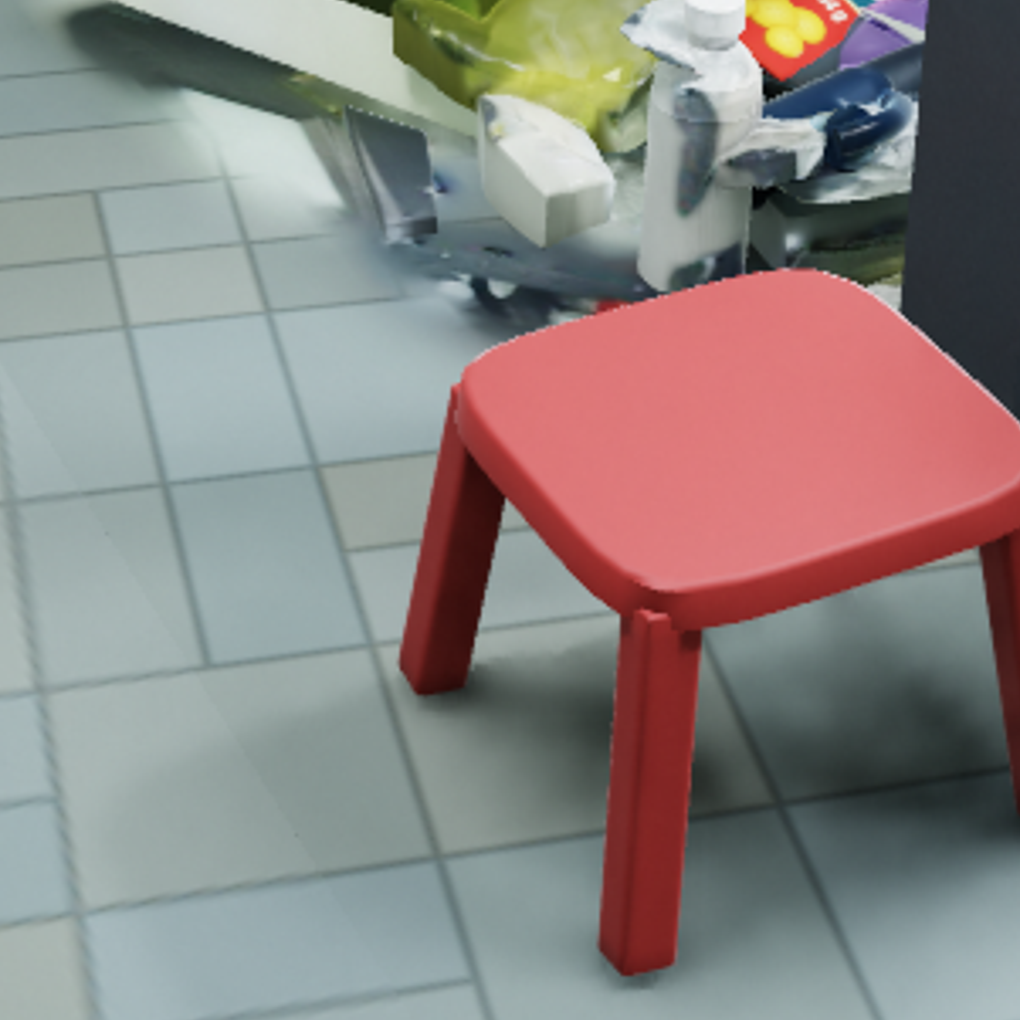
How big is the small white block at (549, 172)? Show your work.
Real size ~ 10.5 cm
Opposite edges: (481, 172), (613, 172)
Apparent size = 613 - 481 = 132 px
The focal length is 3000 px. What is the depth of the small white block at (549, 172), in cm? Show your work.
Distance from the camera = focal length * real size / apparent size = 3000 * 10.5 / 132 = 238.6 cm
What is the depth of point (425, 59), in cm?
232.7
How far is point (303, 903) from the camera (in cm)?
164.3
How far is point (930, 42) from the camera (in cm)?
192.1
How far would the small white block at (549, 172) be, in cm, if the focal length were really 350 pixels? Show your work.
Distance from the camera = focal length * real size / apparent size = 350 * 10.5 / 132 = 27.8 cm
